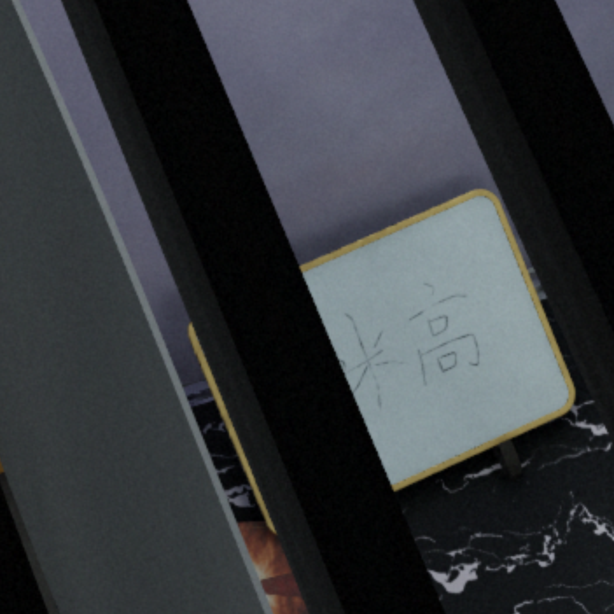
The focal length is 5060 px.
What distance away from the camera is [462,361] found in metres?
4.372

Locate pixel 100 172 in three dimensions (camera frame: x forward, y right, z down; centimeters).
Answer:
(420.1, -17.1, -11.2)

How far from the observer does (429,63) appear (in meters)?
4.261

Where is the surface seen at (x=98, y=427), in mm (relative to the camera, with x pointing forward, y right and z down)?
(3724, -153, 89)

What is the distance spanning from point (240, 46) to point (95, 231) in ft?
2.127

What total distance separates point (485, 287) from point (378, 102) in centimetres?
20.7

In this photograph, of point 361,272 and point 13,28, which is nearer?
point 13,28

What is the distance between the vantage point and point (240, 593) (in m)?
3.350

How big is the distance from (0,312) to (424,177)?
46.1 centimetres

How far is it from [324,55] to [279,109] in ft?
0.236

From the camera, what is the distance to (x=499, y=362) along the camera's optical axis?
172.48 inches

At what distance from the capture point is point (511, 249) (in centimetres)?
438.4

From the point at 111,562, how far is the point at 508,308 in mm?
629

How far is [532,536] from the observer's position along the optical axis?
14.304ft

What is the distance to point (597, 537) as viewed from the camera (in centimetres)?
435.8

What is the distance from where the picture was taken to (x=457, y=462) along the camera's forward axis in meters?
4.368

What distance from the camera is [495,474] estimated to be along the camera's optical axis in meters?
4.393

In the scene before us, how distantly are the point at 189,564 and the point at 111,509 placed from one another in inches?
10.46

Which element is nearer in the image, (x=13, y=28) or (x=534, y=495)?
(x=13, y=28)

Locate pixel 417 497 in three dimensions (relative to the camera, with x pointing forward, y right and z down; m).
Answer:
(4.382, 0.096, 0.165)

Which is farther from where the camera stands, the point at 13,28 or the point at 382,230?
the point at 382,230
